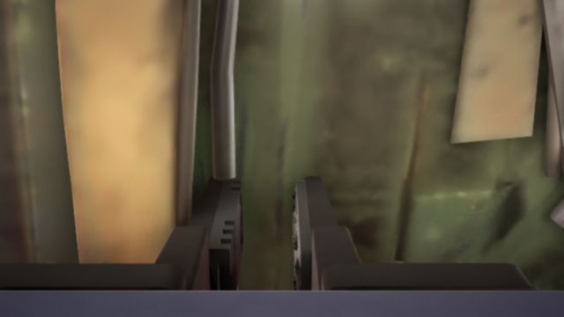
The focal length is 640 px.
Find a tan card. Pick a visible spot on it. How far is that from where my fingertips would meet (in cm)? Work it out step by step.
Where the fingertips would meet: at (265, 209), depth ≈ 14.9 cm
Tan card: at (505, 28), depth ≈ 13.7 cm
Ahead = object depth - fingertip depth = 13.7 - 14.9 = -1.2 cm
Right of the fingertips ≈ 5.1 cm
Down from the fingertips ≈ -3.9 cm
Straight-line distance = sqrt(ahead^2 + right^2 + down^2) = sqrt((-1.2)^2 + 5.1^2 + (-3.9)^2) = 6.5 cm
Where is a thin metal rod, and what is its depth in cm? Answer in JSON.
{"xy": [220, 168], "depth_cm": 14.3}
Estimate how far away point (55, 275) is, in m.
0.080
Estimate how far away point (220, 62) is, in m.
0.135
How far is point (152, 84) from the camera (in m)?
0.114
